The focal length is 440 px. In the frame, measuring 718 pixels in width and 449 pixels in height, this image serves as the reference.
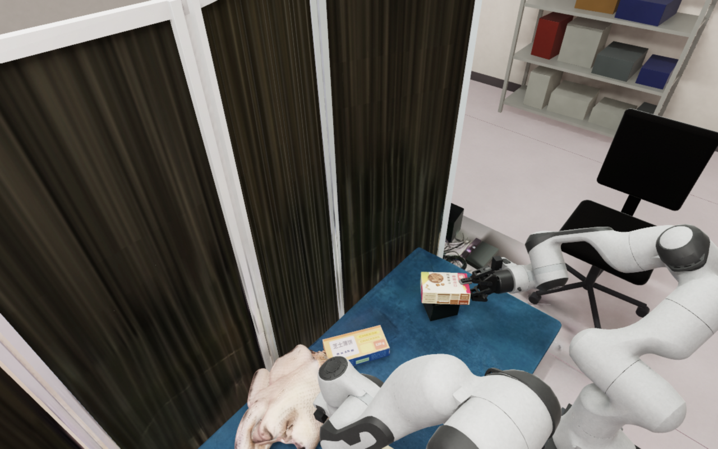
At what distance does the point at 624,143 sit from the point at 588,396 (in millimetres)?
1553

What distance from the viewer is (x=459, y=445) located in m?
0.567

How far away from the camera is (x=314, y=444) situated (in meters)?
1.196

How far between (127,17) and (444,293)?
1.070 m

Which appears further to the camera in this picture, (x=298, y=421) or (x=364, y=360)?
(x=364, y=360)

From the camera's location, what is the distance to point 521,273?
4.666 ft

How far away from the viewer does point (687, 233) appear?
0.999m

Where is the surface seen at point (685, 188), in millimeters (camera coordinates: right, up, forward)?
(1543, 171, 2098)

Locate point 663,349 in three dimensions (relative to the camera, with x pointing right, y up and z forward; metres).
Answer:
(0.658, -0.270, 0.957)

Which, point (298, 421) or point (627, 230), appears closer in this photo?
point (298, 421)

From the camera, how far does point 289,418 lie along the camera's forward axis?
119.5 cm

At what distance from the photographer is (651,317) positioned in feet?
3.248

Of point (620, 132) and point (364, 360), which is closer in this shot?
point (364, 360)

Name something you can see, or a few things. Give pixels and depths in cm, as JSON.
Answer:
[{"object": "cookie box", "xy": [445, 287], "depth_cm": 139.9}]

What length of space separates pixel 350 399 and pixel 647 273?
67.46 inches

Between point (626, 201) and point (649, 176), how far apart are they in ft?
0.728

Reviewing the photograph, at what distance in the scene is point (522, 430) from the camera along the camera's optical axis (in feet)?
1.932

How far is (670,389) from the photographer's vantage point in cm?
93.0
